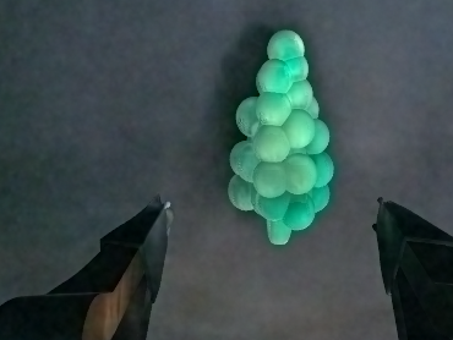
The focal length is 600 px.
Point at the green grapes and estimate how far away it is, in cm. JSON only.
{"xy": [267, 179], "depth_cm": 21.7}
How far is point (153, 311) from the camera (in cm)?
28.1
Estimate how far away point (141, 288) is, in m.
0.17
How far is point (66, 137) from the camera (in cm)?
25.0
